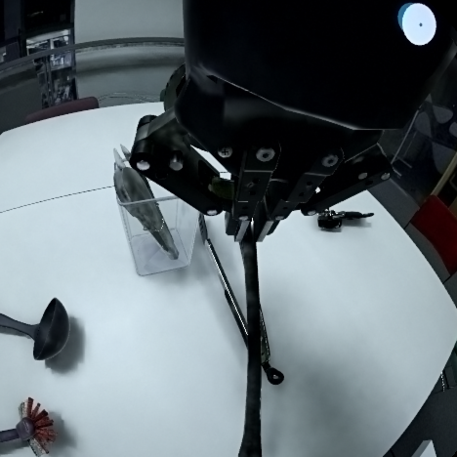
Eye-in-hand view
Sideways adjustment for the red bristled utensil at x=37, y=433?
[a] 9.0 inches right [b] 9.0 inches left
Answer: b
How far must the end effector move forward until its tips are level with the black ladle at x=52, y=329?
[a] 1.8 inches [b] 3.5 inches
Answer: b
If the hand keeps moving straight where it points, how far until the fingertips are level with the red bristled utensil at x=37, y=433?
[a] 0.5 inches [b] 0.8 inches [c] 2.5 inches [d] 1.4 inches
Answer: c
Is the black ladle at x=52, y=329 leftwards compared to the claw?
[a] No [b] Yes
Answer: b
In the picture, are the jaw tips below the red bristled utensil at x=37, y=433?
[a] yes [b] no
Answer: b
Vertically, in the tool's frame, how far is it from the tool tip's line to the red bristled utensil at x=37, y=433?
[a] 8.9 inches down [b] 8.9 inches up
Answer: a
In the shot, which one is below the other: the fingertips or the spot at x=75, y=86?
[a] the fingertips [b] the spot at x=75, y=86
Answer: a
